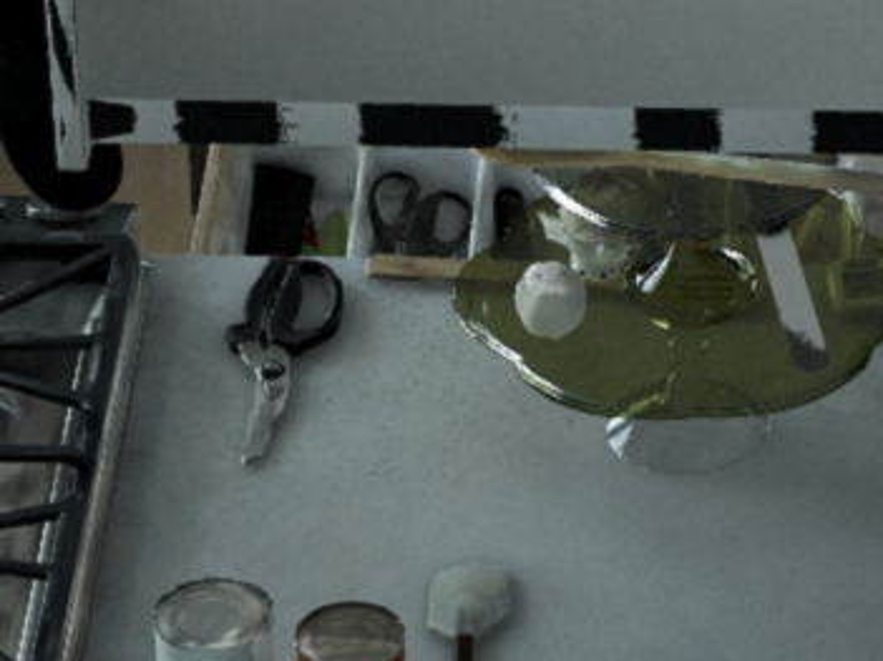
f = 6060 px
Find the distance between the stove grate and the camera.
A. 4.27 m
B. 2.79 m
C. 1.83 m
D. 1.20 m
A.
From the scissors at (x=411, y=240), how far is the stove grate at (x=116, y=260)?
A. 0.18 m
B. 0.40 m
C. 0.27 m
B.
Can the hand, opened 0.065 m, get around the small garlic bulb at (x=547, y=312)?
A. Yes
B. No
A.
